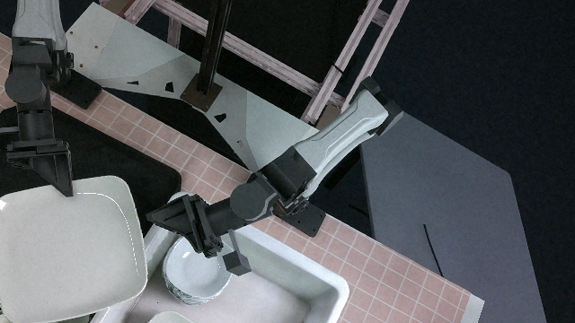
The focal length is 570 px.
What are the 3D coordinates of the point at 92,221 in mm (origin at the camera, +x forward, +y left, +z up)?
(1016, 345, -106)

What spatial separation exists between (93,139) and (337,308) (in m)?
0.65

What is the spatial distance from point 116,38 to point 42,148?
0.51 metres

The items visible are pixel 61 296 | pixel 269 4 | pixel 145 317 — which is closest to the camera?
pixel 61 296

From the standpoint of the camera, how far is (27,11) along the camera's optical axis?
1.00m

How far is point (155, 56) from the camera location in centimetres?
142.0

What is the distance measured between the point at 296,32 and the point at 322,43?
79mm

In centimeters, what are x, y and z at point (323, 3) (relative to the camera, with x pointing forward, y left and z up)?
(165.9, -10.5, 45.8)

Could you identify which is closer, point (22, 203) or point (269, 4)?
point (22, 203)

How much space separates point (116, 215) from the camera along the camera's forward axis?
102.9 cm

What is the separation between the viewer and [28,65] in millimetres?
945

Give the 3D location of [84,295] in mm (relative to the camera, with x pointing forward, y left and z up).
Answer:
(962, 341, -225)

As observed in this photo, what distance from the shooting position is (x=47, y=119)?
1.01 metres

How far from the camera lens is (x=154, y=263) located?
1181mm

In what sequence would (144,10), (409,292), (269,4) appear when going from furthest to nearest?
(269,4) > (144,10) > (409,292)

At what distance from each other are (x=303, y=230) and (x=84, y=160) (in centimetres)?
51.3

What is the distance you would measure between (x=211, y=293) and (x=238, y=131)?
441mm

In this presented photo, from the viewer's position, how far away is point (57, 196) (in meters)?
1.02

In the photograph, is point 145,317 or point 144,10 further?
point 144,10

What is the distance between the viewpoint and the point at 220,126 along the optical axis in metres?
1.39

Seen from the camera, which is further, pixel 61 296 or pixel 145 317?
pixel 145 317

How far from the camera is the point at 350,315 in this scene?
127.7 centimetres

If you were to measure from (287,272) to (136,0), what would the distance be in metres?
0.81
